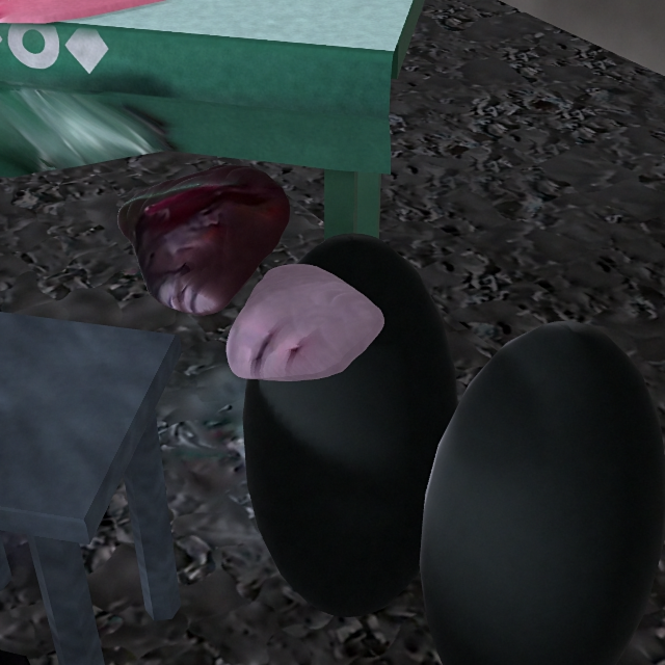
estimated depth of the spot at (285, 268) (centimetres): 103.6
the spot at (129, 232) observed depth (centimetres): 104.2
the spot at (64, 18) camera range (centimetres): 93.2
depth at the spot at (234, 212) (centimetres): 100.2
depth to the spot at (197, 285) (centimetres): 96.8
